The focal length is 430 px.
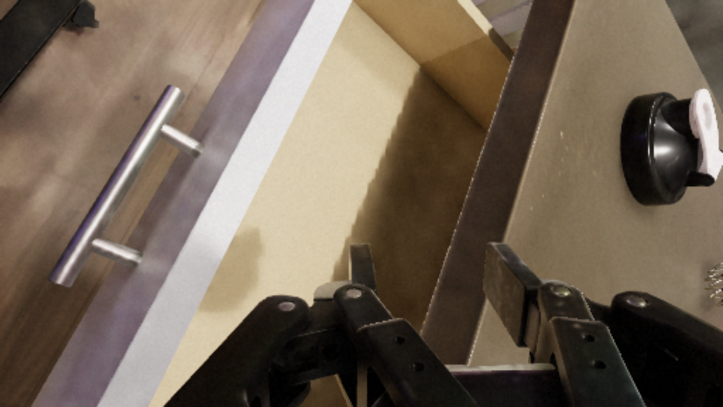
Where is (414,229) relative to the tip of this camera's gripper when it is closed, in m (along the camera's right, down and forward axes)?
(0.029, 0.003, 0.275)

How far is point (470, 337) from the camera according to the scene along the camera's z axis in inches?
9.52

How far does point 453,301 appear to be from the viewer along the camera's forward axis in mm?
263

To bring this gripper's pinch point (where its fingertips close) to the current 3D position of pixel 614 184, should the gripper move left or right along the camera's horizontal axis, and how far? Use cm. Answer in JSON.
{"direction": "right", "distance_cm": 17.7}

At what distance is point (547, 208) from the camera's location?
28.4cm

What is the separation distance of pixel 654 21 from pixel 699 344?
40.5cm

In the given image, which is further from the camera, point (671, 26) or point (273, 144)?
point (671, 26)

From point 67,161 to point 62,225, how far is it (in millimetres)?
133

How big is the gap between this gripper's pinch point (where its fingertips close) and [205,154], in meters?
0.157

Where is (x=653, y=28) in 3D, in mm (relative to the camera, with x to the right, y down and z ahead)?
(267, -160, 393)

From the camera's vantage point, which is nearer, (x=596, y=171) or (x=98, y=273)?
(x=596, y=171)

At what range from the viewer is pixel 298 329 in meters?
0.109

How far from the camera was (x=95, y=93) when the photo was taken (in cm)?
93.4

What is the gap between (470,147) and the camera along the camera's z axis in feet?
1.642

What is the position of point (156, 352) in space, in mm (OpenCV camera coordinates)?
(-90, 65, 187)

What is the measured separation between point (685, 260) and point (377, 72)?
35.8 cm

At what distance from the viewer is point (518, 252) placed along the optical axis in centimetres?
26.5

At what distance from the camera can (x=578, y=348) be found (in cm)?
9.1

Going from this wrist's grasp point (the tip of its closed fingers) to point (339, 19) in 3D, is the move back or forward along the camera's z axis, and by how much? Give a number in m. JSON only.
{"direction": "forward", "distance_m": 0.077}

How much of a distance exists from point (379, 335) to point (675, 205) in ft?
1.446

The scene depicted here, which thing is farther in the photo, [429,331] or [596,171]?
[596,171]

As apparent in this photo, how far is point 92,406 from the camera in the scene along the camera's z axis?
17.9 centimetres

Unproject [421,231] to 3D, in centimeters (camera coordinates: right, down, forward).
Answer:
(6.3, 2.9, 45.1)

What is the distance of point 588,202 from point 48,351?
40.39 inches

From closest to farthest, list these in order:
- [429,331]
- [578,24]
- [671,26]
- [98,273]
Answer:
1. [429,331]
2. [578,24]
3. [671,26]
4. [98,273]

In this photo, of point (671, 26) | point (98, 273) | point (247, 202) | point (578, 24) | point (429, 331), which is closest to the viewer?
point (247, 202)
